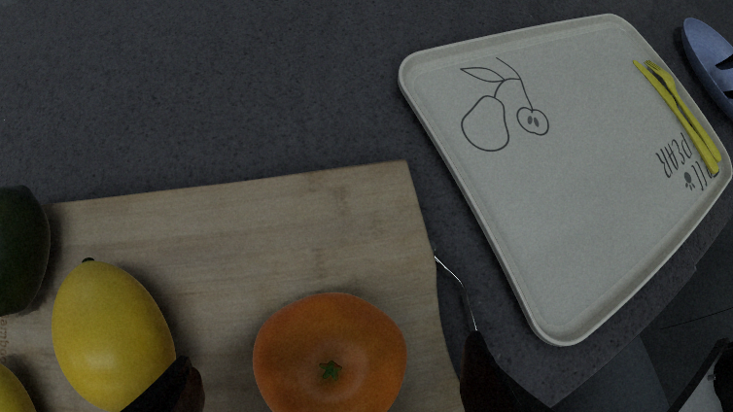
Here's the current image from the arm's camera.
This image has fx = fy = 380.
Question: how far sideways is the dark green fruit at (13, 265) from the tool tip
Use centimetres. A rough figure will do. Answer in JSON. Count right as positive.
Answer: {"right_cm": -18}

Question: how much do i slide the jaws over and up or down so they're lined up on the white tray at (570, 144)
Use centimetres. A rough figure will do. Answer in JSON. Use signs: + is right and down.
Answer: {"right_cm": 21, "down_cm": -6}

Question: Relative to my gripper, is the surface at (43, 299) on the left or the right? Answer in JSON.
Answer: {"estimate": "left"}

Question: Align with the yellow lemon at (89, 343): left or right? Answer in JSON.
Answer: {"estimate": "left"}

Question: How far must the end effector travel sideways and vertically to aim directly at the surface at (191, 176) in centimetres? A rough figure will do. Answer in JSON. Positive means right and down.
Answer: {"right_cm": -10, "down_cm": -4}

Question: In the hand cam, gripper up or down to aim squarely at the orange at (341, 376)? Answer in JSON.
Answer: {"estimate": "down"}

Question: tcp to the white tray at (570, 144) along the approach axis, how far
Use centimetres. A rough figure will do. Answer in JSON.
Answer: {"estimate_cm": 17}

